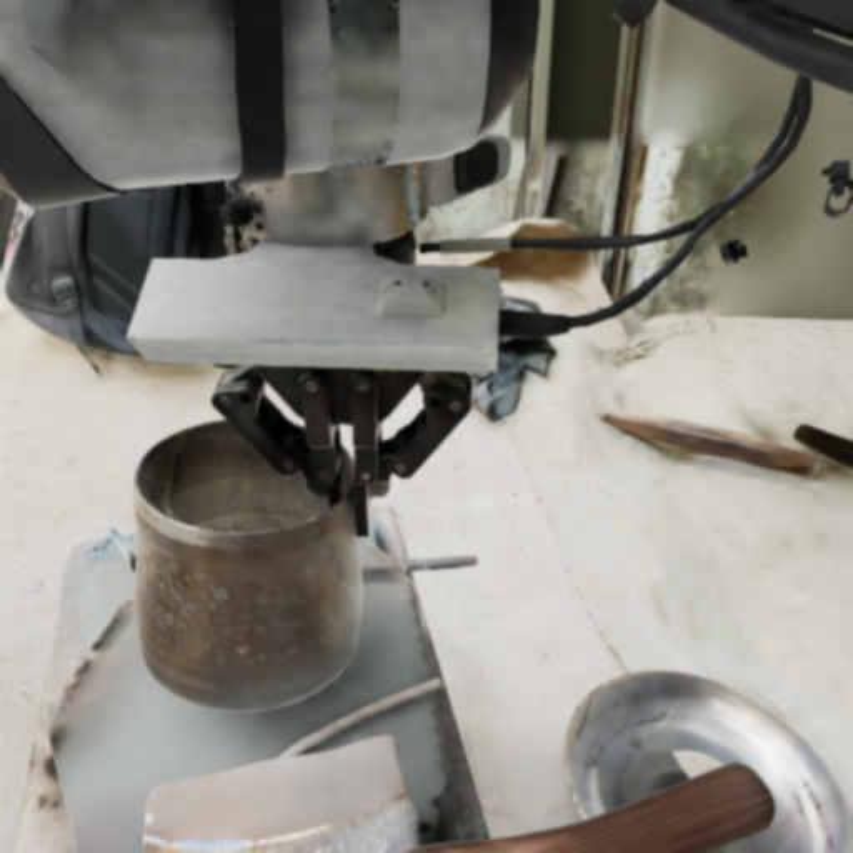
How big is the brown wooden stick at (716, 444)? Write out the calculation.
Real size ≈ 28.5 cm
Edges: (606, 422), (816, 464)
Apparent size = √((816 − 606)² + (464 − 422)²) = 214 px
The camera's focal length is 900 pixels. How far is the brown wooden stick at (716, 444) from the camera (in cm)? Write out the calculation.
Depth = focal length × real size ÷ apparent size = 900 × 28.5 ÷ 214 = 119.9 cm
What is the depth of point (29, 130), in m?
0.227
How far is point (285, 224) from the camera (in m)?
0.359
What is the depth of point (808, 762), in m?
0.836
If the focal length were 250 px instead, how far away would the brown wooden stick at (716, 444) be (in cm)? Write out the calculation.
Depth = focal length × real size ÷ apparent size = 250 × 28.5 ÷ 214 = 33.3 cm
